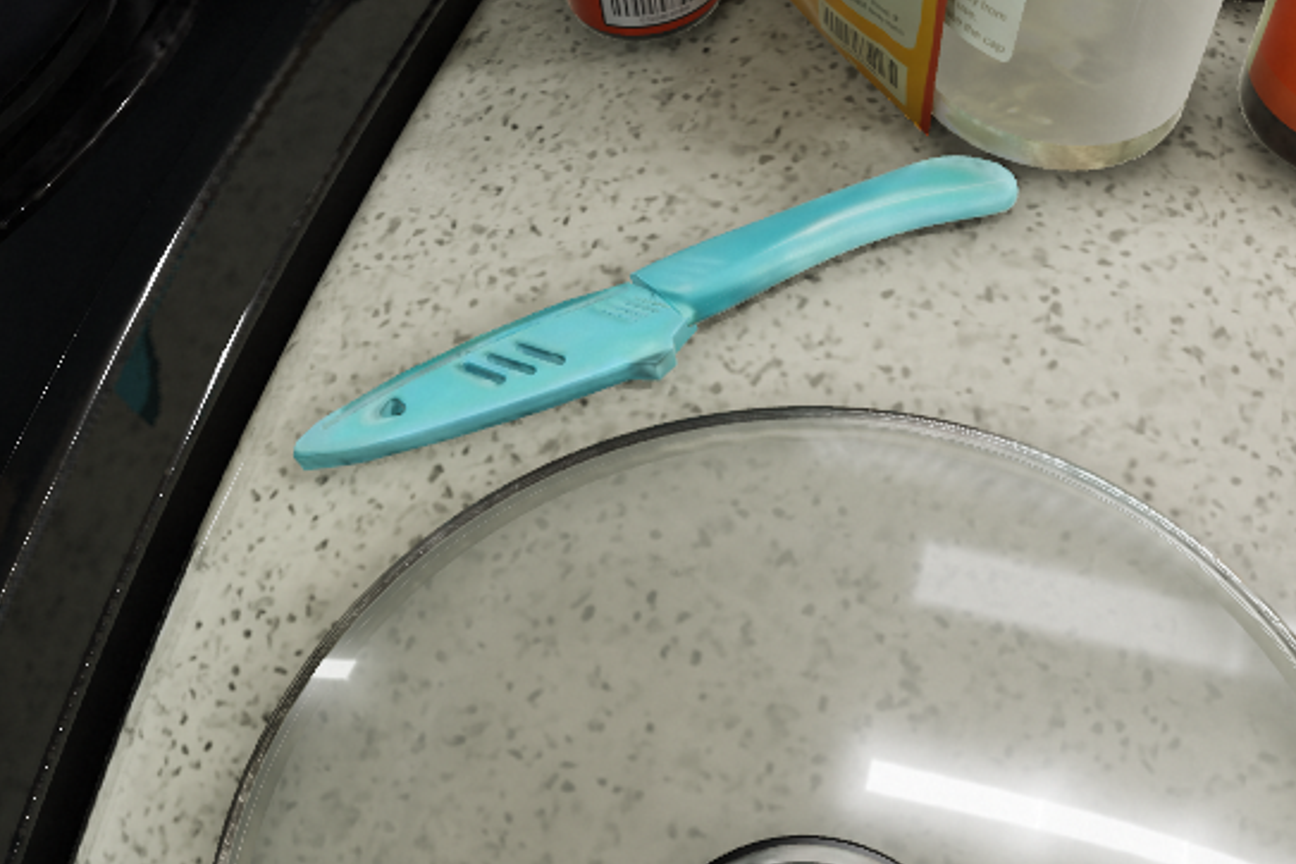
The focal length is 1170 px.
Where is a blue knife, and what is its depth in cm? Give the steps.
Location: (600, 337)
Opposite edges: (303, 469), (1009, 172)
Span in pixels = sqrt((1009 - 303)**2 + (469 - 172)**2) = 766 px
Actual span ~ 20.0 cm
Depth = focal length * actual span / span in pixels = 1170 * 20.0 / 766 = 30.5 cm
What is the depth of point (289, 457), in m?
0.28
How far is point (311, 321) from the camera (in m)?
0.30
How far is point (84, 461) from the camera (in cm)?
23.0
